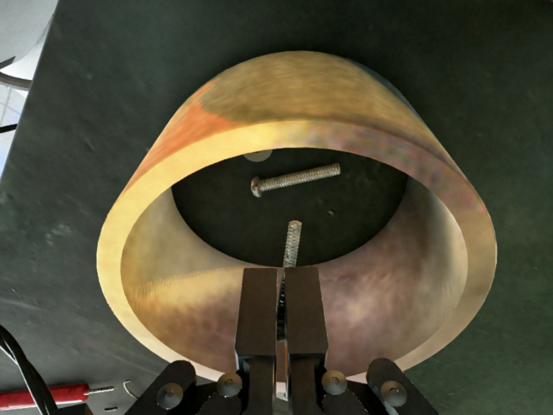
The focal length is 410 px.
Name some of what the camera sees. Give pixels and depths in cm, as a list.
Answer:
- red test probe [75,396]: 21.0 cm

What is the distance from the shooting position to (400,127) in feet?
0.245

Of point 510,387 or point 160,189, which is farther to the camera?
point 510,387

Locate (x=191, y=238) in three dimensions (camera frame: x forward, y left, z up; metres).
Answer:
(0.148, 0.030, -0.011)

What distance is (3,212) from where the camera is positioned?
6.06 inches

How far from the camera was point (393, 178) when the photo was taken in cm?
13.1

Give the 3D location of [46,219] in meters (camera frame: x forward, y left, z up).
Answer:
(0.154, 0.086, -0.004)

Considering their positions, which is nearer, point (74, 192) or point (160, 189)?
point (160, 189)

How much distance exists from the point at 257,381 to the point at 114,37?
9.6 centimetres

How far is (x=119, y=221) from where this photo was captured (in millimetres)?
87

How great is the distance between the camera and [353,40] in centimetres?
10.9

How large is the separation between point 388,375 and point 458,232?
3.3 cm

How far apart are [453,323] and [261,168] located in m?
0.071

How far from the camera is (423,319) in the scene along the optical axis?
105 mm

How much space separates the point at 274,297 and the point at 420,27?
77 millimetres

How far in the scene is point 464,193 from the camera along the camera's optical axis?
76mm

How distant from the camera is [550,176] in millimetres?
126

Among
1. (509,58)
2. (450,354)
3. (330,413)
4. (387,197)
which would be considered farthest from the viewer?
(450,354)
